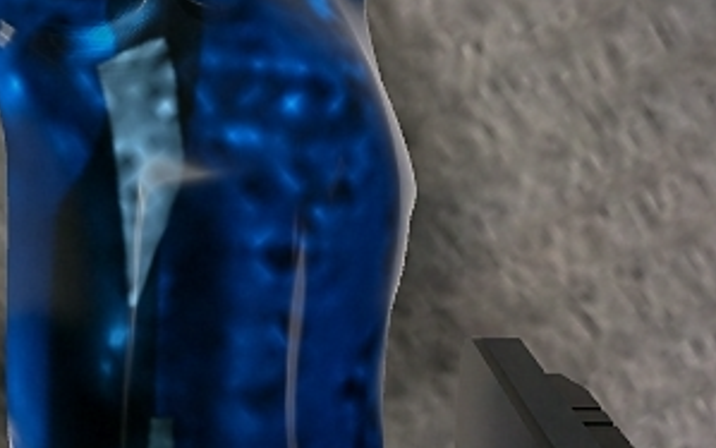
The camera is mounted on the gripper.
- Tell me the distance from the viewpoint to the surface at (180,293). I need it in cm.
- 12.5 cm
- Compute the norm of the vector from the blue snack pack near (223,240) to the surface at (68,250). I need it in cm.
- 2.0 cm
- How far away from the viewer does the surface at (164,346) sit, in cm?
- 12.6 cm
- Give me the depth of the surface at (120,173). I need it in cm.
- 12.4 cm
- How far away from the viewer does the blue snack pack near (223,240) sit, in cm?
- 12.4 cm
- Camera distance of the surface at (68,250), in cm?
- 12.9 cm
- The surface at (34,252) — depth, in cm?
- 13.3 cm
